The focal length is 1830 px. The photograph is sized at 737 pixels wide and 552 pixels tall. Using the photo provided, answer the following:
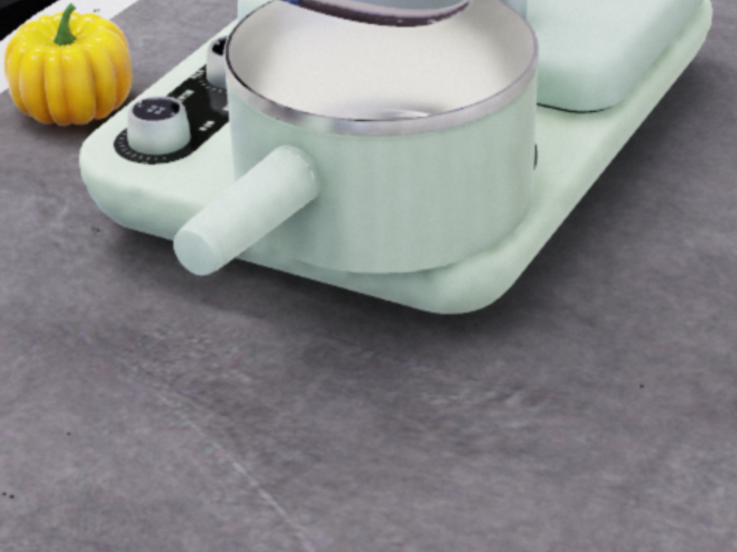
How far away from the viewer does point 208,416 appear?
912 millimetres

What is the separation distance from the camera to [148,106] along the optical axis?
1024 millimetres

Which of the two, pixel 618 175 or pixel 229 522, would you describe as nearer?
pixel 229 522

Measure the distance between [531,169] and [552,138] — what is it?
8.0 centimetres

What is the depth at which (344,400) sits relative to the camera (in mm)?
920

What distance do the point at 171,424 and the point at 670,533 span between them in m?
0.251

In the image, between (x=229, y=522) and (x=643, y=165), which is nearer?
(x=229, y=522)

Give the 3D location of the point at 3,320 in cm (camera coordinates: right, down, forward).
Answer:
(-19.6, 2.4, 98.4)

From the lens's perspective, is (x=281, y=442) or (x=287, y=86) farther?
(x=287, y=86)

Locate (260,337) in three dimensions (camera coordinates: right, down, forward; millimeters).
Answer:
(-57, 32, 966)

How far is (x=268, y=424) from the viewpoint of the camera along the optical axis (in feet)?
2.972

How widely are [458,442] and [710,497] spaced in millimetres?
124

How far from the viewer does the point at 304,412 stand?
0.913 metres

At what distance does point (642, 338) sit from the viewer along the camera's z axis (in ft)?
3.142

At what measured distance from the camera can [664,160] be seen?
3.631 ft

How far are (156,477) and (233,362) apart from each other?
96 mm

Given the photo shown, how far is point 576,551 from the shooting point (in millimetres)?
825
